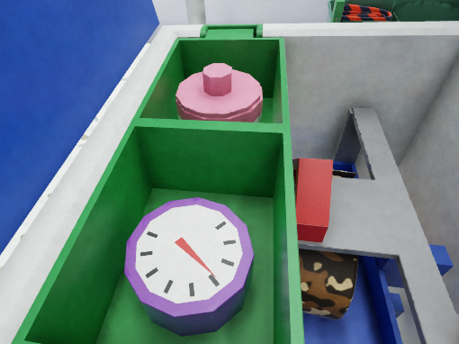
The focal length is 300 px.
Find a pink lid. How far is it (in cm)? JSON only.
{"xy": [203, 99], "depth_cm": 16.0}
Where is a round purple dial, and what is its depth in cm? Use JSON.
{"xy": [190, 271], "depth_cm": 10.3}
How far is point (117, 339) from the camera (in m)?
0.107
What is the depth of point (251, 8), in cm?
66.4
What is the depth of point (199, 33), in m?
0.194
